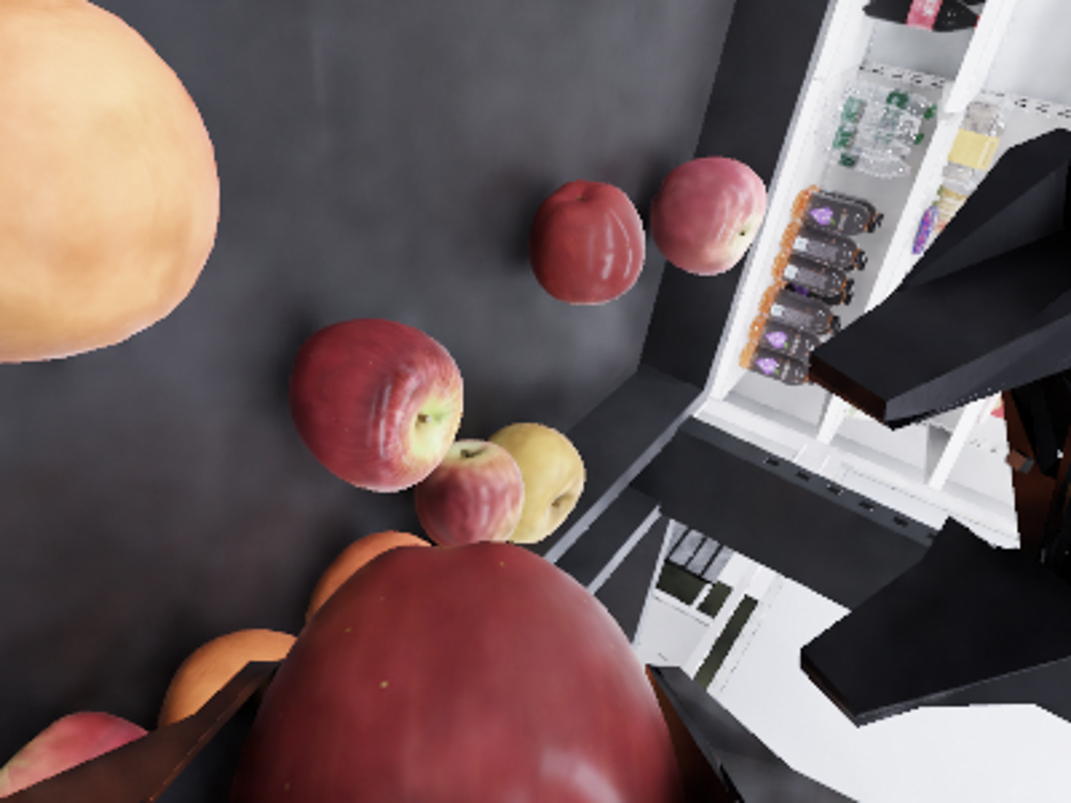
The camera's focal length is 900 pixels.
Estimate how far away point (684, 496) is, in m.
0.887
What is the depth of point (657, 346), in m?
0.918
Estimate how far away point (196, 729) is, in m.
0.138
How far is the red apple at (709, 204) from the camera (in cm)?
69.0
